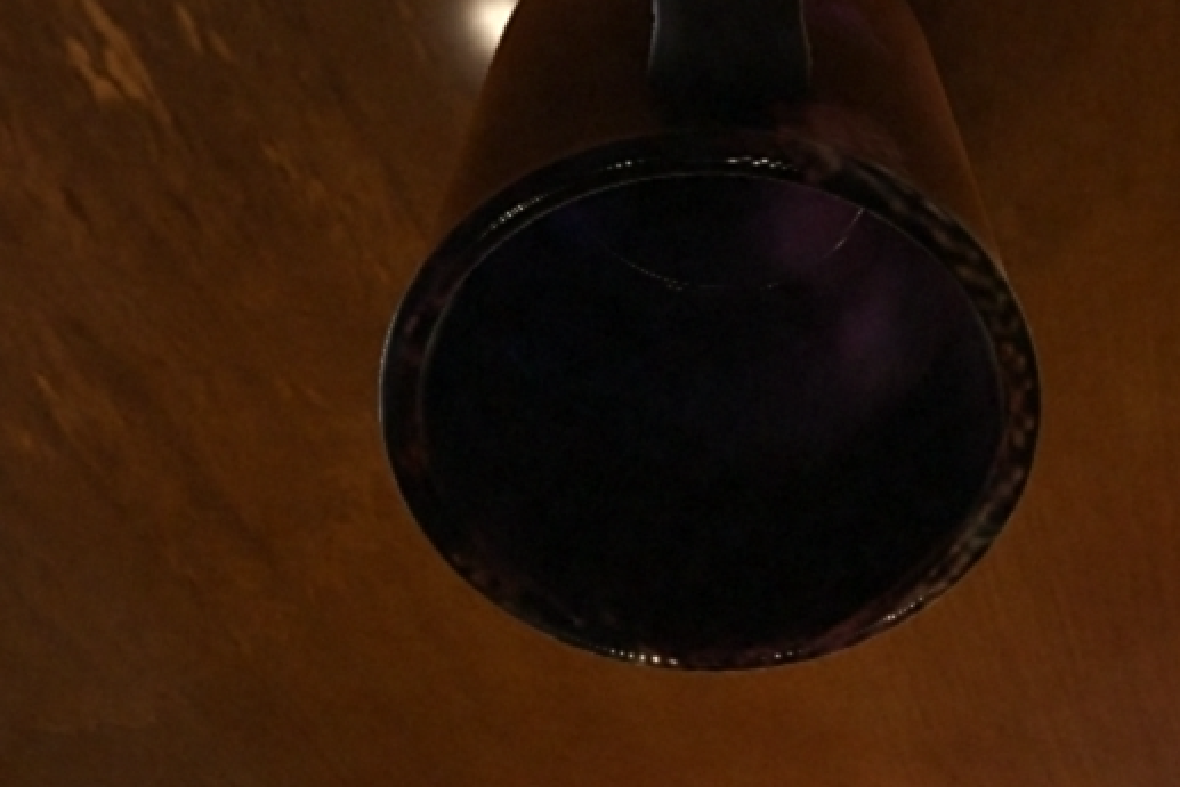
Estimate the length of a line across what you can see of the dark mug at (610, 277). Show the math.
Real span ≈ 7.7 cm
Edge pixels: (381, 360), (964, 152)
Apparent span = √((964 − 381)² + (360 − 152)²) = 619 px
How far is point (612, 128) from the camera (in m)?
0.138
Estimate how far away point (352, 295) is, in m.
0.254
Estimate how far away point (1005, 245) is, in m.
0.246
